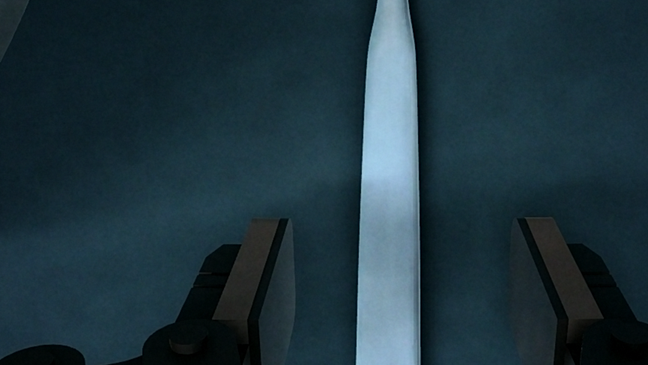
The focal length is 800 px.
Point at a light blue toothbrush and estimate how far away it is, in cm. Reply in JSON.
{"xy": [388, 259], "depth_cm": 17.0}
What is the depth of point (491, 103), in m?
0.16
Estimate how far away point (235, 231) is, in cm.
18.2
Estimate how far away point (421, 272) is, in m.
0.18
